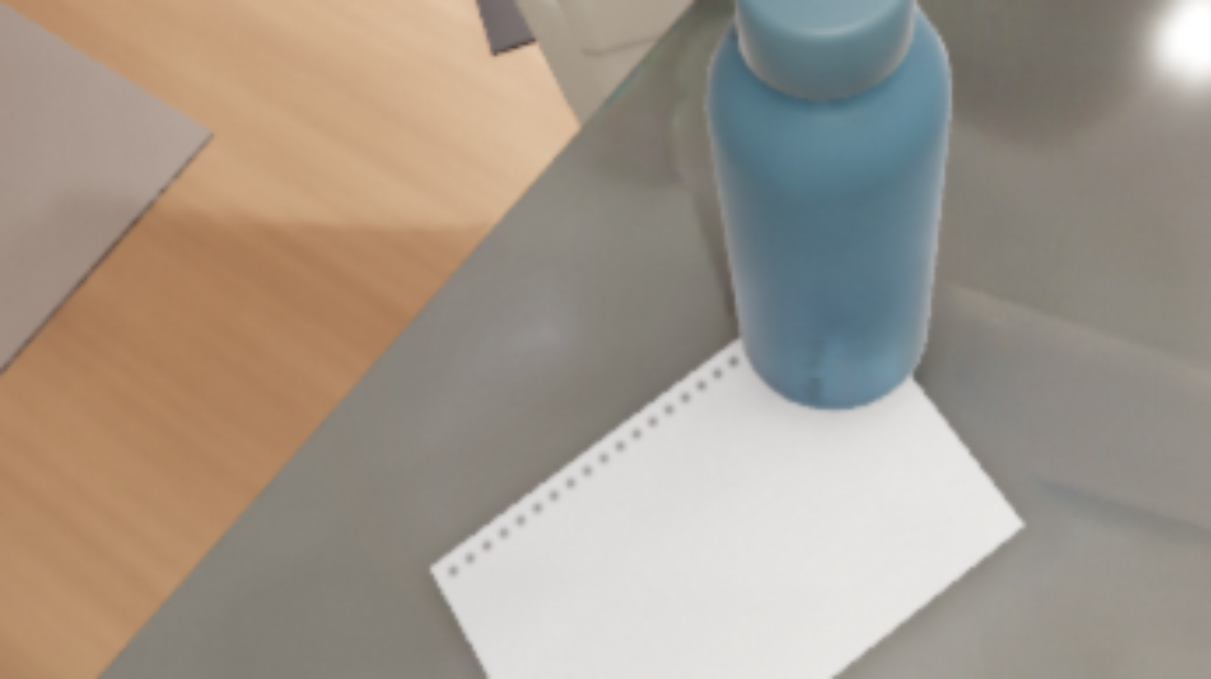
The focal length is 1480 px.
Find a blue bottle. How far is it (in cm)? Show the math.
Position in the image: (838, 215)
Endpoints: (721, 217), (941, 205)
Apparent size = sqrt((941 - 721)**2 + (217 - 205)**2) = 220 px
Actual size ~ 6.6 cm
Distance = focal length * actual size / apparent size = 1480 * 6.6 / 220 = 44.4 cm
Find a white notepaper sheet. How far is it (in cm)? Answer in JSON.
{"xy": [782, 558], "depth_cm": 52.5}
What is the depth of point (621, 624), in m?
0.524
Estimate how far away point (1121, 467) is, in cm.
52.3
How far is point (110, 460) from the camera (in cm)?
150.1
